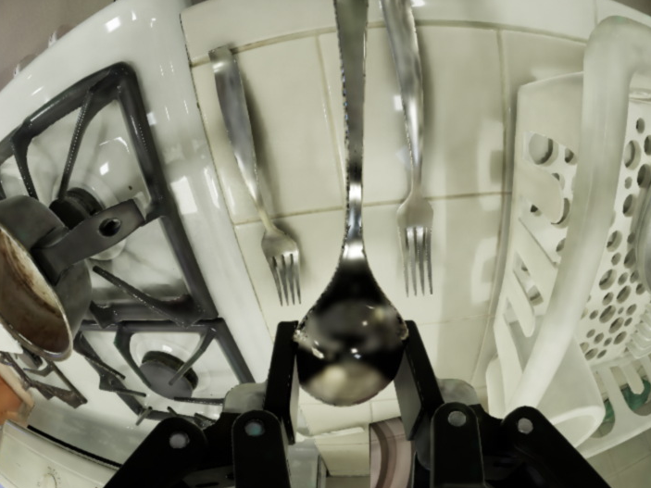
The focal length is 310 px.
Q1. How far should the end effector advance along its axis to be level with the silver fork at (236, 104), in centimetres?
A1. 10.4 centimetres

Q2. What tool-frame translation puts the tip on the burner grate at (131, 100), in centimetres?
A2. 13.6 centimetres left; 9.3 centimetres up; 11.1 centimetres forward

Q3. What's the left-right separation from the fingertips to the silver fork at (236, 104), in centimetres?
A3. 5.9 centimetres left

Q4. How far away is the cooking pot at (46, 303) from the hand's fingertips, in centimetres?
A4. 33.9 centimetres

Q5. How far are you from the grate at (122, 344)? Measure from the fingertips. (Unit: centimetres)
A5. 29.0 centimetres

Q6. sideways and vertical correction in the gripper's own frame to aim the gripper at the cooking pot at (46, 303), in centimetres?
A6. 31.0 centimetres left; 8.1 centimetres down

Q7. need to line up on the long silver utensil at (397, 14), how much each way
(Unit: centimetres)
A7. 3.3 centimetres right; 13.4 centimetres up

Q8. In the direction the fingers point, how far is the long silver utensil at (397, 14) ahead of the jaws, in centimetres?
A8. 9.9 centimetres

